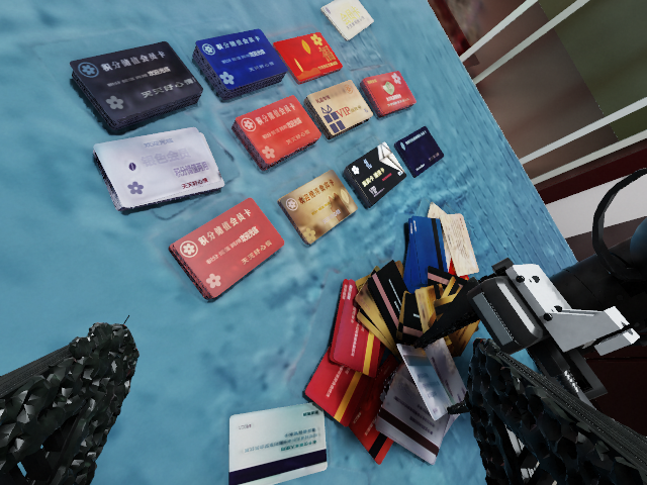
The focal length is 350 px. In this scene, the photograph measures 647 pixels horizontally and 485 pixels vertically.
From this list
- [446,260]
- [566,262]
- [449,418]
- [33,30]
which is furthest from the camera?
[566,262]

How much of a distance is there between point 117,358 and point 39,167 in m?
0.242

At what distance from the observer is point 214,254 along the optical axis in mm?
296

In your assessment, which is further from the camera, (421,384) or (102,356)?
(421,384)

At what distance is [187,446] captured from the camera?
256 millimetres

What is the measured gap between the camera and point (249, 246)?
1.034 feet

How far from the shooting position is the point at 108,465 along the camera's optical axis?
0.229 m

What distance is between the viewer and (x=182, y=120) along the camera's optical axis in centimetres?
32.8

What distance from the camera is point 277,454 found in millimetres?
285

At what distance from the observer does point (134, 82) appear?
29.6 cm

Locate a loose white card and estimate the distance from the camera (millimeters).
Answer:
[286,454], 289 millimeters

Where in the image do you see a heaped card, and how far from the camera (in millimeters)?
(349, 343), 340 millimeters

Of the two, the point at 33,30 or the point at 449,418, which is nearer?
the point at 33,30

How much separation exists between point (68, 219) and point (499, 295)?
0.294 m

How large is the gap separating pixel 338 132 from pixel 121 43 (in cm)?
22.7

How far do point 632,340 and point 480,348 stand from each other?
0.431 feet

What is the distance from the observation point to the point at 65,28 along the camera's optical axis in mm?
295

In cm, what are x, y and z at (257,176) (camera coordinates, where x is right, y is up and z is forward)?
(-6.6, 6.6, 35.4)

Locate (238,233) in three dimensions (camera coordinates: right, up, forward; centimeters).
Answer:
(-7.5, 0.8, 31.3)
